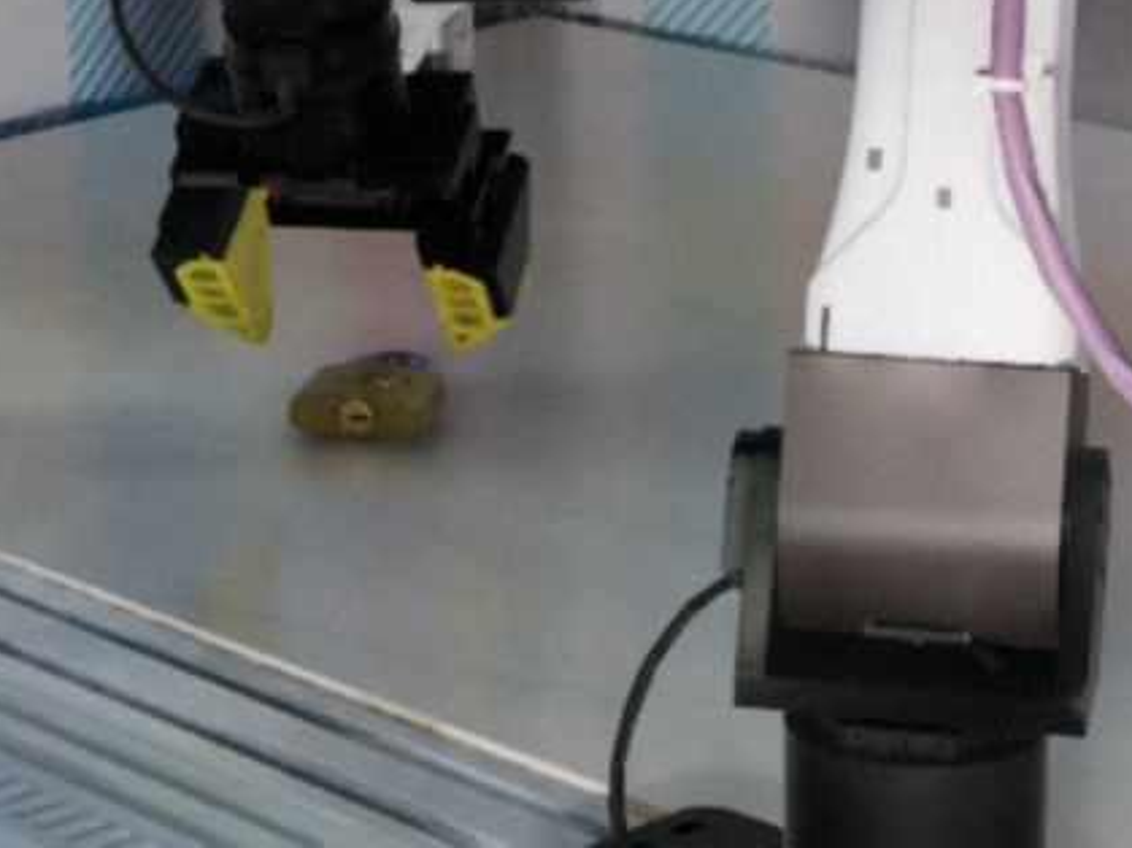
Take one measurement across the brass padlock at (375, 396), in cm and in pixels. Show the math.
Actual size ≈ 5.5 cm
Opposite edges: (295, 396), (445, 396)
Size in the image = 445 - 295 = 150 px
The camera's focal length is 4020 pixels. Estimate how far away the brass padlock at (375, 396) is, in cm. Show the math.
Depth = focal length · actual size / size in the image = 4020 · 5.5 / 150 = 147.4 cm
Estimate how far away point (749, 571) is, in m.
0.954
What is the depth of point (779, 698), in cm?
94.6
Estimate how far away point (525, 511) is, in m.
1.344
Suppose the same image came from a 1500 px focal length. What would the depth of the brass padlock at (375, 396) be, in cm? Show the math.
Depth = focal length · actual size / size in the image = 1500 · 5.5 / 150 = 55.0 cm
